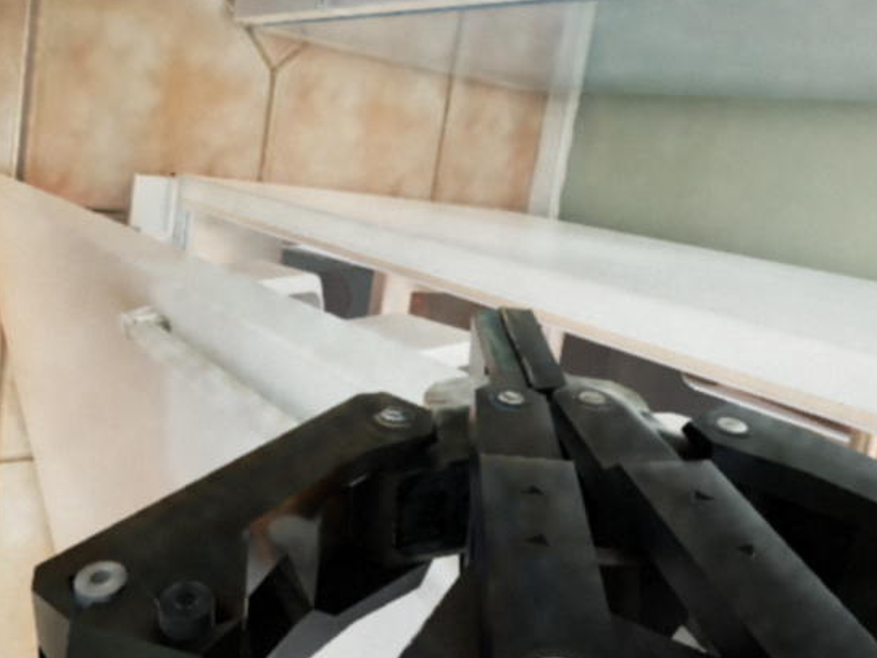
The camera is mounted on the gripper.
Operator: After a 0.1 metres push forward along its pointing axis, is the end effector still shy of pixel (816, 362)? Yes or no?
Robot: yes
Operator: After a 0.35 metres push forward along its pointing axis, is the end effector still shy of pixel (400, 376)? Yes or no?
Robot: no
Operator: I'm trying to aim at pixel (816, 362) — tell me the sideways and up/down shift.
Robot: 0.219 metres right and 0.122 metres down, then it's aligned.
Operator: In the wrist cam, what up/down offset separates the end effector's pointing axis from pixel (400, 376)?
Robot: Roughly 0.085 metres down.
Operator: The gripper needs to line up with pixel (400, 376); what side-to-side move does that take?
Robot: Just about 0.009 metres left.
